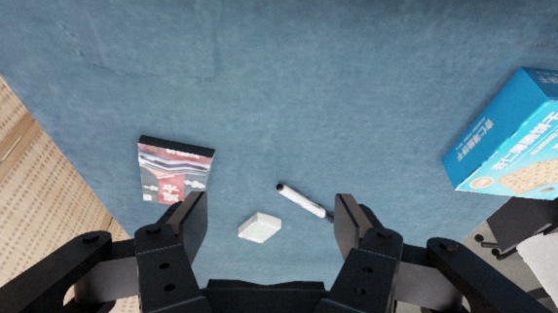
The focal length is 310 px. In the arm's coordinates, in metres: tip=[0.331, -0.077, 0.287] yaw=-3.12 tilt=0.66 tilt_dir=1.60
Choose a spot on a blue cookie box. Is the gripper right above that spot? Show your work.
Blue cookie box: pixel (526, 144)
Going straight down, the gripper lands at: (274, 18)
Offset right in the picture: about 0.271 m
Offset up in the picture: about -0.115 m
Picture right, in the arm's axes = (cos(yaw), sin(yaw)) = (cos(-3.12), sin(-3.12)) = (-1.000, -0.022)
Picture up, in the arm's axes = (-sin(yaw), cos(yaw)) = (0.022, -1.000)
Move = offset right * picture right + offset up * picture up = 0.271 * (-1.000, -0.022) + (-0.115) * (0.022, -1.000) = (-0.274, 0.109) m
New position = tip + move = (0.331, -0.077) + (-0.274, 0.109) = (0.057, 0.032) m
Distance to move = sqrt((-0.274)^2 + 0.109^2) = 0.295 m
Lined up (within 0.02 m)? 0.295 >= 0.02, so no
